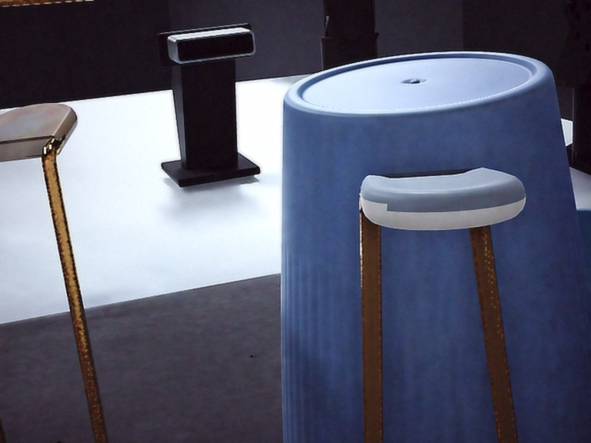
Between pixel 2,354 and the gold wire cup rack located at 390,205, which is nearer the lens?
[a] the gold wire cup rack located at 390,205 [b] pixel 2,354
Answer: a
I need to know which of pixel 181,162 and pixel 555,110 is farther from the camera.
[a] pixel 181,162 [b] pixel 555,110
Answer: a
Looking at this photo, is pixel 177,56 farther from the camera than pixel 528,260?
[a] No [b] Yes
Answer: b
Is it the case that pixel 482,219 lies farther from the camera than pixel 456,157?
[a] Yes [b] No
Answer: b
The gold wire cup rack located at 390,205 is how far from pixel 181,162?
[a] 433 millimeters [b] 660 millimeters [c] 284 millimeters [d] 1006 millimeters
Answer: b
